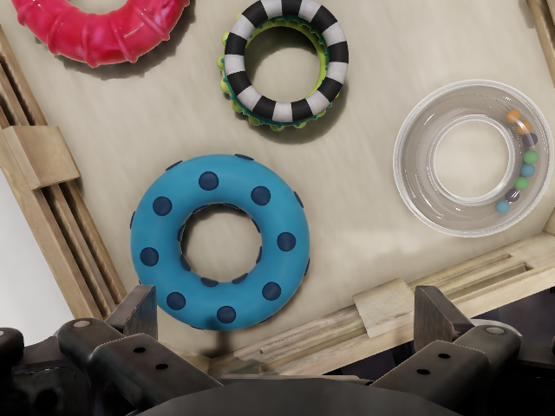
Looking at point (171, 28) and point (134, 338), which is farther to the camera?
point (171, 28)

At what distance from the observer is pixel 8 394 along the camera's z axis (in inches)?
4.63

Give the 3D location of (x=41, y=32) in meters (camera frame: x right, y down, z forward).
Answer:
(-0.117, -0.087, 0.260)

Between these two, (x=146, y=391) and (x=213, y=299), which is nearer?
(x=146, y=391)

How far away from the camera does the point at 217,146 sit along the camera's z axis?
292 mm

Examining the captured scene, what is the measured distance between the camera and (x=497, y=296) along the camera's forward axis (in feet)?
0.823

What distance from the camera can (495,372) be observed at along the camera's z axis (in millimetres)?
112

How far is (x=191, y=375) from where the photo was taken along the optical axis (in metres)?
0.095

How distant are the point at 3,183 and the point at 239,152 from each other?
0.136m

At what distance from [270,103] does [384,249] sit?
0.355ft

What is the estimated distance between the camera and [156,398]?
89mm

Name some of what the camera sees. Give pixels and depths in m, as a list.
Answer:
- clear ring (420, 178): 0.273 m
- striped ring (249, 16): 0.248 m
- blue ring (273, 271): 0.274 m

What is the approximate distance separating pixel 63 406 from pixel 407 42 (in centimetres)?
24.2

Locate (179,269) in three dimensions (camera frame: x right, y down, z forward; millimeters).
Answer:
(-52, 33, 279)

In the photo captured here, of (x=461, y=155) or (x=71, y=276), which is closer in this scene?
(x=71, y=276)

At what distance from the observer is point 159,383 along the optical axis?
92 mm

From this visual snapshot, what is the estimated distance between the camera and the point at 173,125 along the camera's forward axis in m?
0.290

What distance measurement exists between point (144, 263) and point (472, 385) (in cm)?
20.1
